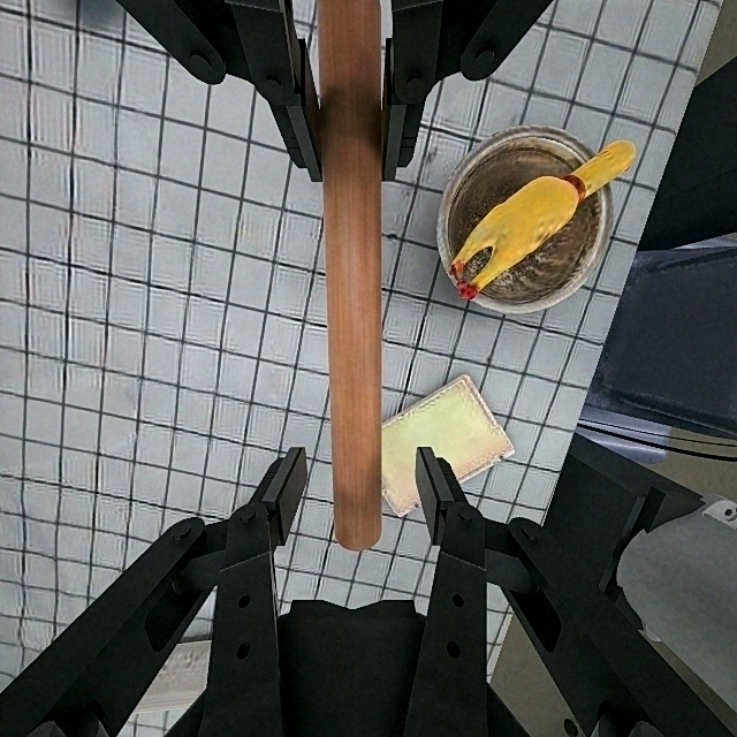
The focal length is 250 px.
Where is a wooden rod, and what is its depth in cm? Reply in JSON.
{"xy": [344, 51], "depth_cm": 9.2}
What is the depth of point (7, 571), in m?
0.292
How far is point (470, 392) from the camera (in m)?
0.244
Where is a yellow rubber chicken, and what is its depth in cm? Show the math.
Location: (526, 212)
Edge pixels: (521, 189), (555, 232)
Span in pixels = √((555 - 521)² + (232 - 189)²) = 55 px
Physical span ≈ 3.8 cm
Depth = focal length · physical span / span in pixels = 250 · 3.8 / 55 = 17.3 cm
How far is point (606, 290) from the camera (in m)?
0.240
